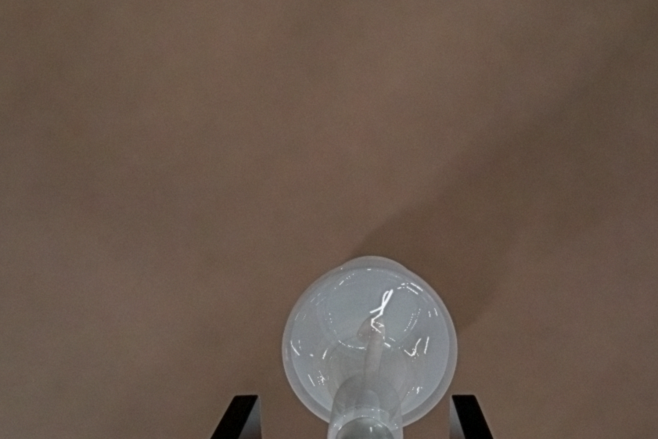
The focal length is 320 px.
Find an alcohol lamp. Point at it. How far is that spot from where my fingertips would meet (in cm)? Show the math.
Where the fingertips would meet: at (357, 410), depth ≈ 10.4 cm
Alcohol lamp: at (371, 335), depth ≈ 12.6 cm
Forward = object depth - fingertip depth = 12.6 - 10.4 = 2.2 cm
Right of the fingertips ≈ 0.4 cm
Down from the fingertips ≈ -1.5 cm
Distance = sqrt(forward^2 + right^2 + down^2) = sqrt(2.2^2 + 0.4^2 + (-1.5)^2) = 2.7 cm
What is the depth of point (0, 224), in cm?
18.5
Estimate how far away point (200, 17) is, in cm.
16.8
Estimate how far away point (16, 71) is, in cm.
17.3
